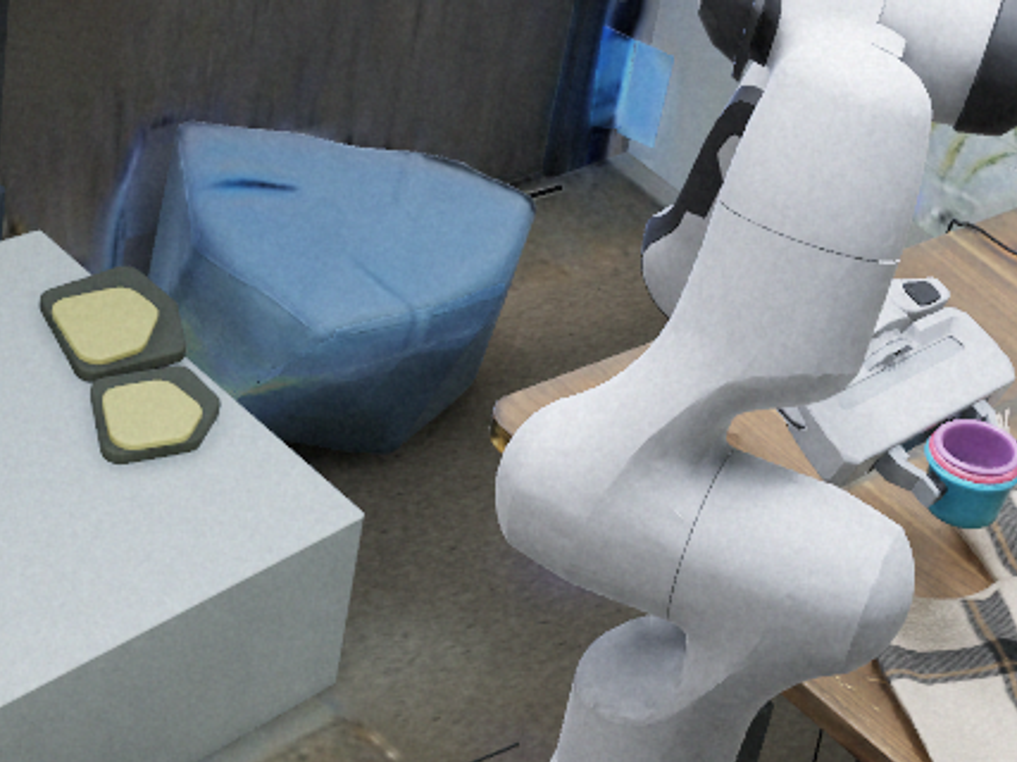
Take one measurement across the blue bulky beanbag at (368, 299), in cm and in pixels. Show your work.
True span: about 42.8 cm
Edge pixels: (152, 258), (495, 323)
Apparent span = sqrt((495 - 152)^2 + (323 - 258)^2) = 349 px
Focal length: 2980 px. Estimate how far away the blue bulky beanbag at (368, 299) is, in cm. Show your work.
Distance = focal length * true span / apparent span = 2980 * 42.8 / 349 = 365.5 cm
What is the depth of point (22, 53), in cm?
348.2
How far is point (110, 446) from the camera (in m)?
3.204
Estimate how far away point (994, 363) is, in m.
2.232
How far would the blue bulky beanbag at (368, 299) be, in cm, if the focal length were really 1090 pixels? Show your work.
Distance = focal length * true span / apparent span = 1090 * 42.8 / 349 = 133.7 cm
